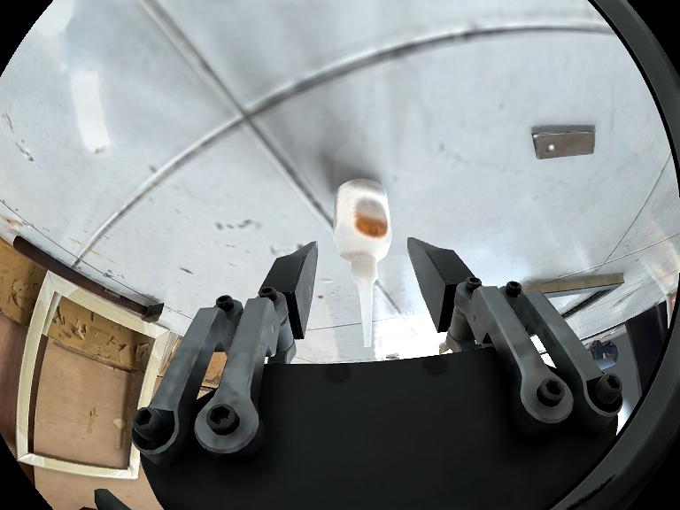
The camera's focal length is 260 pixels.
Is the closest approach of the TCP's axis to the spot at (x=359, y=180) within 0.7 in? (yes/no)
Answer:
No.
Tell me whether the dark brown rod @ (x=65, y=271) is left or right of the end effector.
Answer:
Left for the dark brown rod @ (x=65, y=271).
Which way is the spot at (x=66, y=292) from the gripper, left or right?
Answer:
Confirmed: left.
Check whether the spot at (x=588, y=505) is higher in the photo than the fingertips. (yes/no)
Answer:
No.
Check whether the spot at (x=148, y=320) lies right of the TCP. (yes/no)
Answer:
No.
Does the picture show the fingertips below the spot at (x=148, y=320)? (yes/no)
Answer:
No.
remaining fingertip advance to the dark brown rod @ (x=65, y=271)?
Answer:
4.4 cm from the fingertips.
